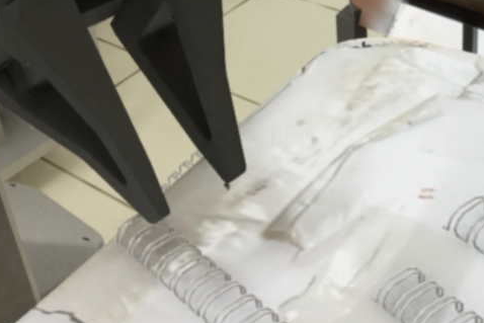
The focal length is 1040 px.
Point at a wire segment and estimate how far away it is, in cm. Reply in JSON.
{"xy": [273, 313], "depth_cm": 32.8}
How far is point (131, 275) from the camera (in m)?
0.362
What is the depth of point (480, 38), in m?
0.903
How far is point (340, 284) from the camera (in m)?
0.342
